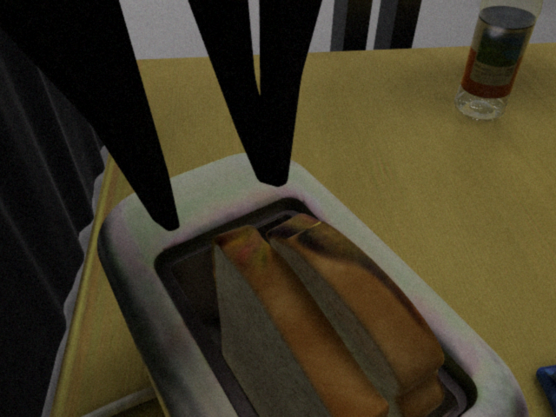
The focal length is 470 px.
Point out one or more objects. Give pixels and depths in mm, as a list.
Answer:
- clear water bottle (491,85): 560 mm
- toaster power cord (112,411): 331 mm

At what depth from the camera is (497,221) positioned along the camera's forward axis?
0.47 meters

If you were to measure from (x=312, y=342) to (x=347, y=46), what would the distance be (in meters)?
0.79

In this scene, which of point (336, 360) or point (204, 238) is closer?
point (336, 360)

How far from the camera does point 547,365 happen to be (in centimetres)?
36.5

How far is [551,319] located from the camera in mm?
394

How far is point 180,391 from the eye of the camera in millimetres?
188

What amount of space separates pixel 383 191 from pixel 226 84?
15.06 inches

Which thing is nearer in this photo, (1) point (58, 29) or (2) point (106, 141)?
(1) point (58, 29)

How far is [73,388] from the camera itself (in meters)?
0.35

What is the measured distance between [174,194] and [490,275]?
0.31 meters

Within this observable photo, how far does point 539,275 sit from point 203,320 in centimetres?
31.6

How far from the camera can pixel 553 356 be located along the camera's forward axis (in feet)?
1.21

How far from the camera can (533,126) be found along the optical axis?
1.942 ft

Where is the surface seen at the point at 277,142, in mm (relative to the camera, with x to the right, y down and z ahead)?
(0, -18, 130)

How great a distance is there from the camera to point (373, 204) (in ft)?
1.61

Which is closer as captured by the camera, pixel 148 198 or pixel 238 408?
pixel 148 198

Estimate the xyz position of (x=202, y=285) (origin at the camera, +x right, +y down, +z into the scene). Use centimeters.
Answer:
(-4.3, 4.4, 27.0)
